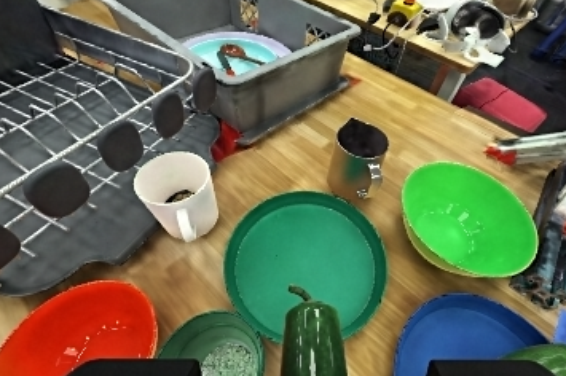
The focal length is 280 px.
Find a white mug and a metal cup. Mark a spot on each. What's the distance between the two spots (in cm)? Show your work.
White mug: pixel (196, 176), depth ≈ 33.5 cm
Metal cup: pixel (367, 160), depth ≈ 33.7 cm
Difference across the image ≈ 20.9 cm
Depth difference = 33.7 − 33.5 = 0.2 cm
Total distance = √(difference across the image² + depth difference²) = √(20.9² + 0.2²) = 20.9 cm
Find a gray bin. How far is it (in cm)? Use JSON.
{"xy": [155, 21], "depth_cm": 57.4}
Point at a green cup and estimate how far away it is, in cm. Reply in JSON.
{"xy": [217, 333], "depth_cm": 24.1}
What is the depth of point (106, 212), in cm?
31.7
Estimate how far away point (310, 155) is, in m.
0.448
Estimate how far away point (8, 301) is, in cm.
27.3
